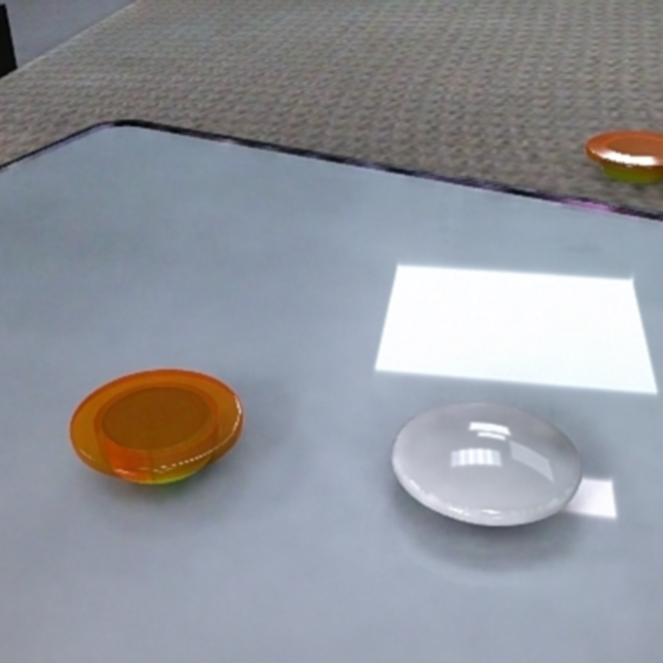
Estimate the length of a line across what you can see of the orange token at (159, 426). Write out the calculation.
Real size ≈ 3.0 cm
Endpoints: (70, 426), (242, 426)
Size in pixels = 242 - 70 = 172 px
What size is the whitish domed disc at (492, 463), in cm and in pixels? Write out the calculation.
Real size ≈ 2.9 cm
Endpoints: (392, 463), (581, 463)
Size in pixels = 581 - 392 = 189 px
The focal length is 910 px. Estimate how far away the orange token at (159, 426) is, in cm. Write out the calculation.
Depth = focal length * real size / size in pixels = 910 * 3.0 / 172 = 15.9 cm
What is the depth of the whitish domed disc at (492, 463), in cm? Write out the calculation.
Depth = focal length * real size / size in pixels = 910 * 2.9 / 189 = 14.0 cm
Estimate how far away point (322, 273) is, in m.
0.217
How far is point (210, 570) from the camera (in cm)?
13.7
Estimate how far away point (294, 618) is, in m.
0.128
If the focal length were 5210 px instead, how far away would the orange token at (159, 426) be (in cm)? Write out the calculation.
Depth = focal length * real size / size in pixels = 5210 * 3.0 / 172 = 90.9 cm
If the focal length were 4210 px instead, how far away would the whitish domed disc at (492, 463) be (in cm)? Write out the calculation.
Depth = focal length * real size / size in pixels = 4210 * 2.9 / 189 = 64.6 cm
